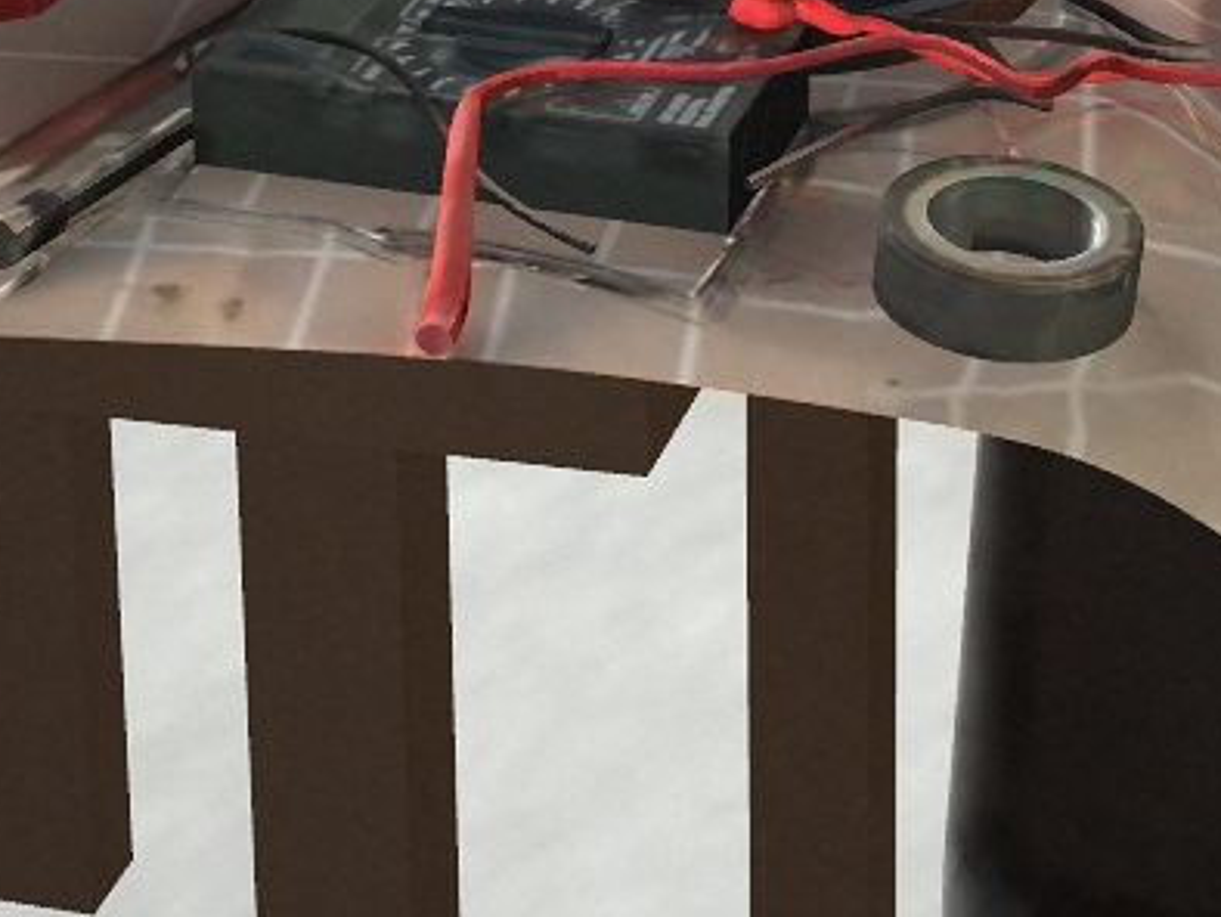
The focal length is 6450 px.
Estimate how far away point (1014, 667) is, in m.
1.671
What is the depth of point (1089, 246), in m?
1.398
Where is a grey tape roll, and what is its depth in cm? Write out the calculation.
Position in the image: (1008, 305)
Endpoints: (877, 242), (1140, 275)
Apparent span = √((1140 - 877)² + (275 - 242)²) = 265 px
Real span ≈ 5.7 cm
Depth = focal length × real span / apparent span = 6450 × 5.7 / 265 = 138.7 cm
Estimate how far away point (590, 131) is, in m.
1.404
